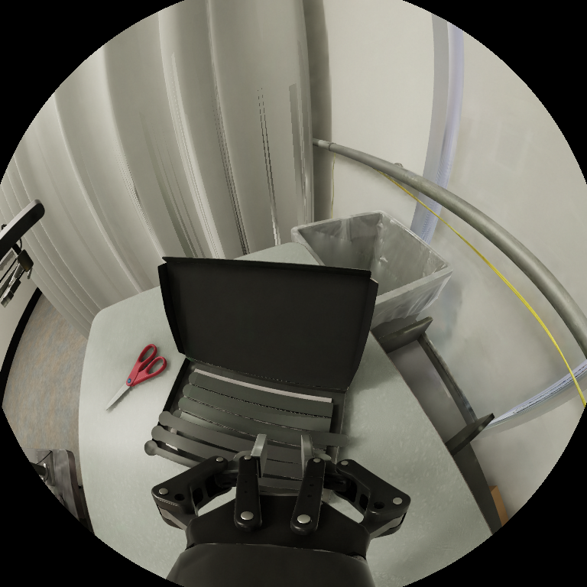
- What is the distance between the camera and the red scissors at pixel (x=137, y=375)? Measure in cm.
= 30
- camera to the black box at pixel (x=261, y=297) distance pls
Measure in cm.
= 24
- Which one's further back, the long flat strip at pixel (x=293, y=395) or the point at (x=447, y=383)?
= point at (x=447, y=383)
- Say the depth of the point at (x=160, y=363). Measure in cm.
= 32
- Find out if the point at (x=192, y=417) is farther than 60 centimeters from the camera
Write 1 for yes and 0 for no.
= 0
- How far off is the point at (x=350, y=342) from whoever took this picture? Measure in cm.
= 24
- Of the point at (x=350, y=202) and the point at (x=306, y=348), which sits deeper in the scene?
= point at (x=350, y=202)
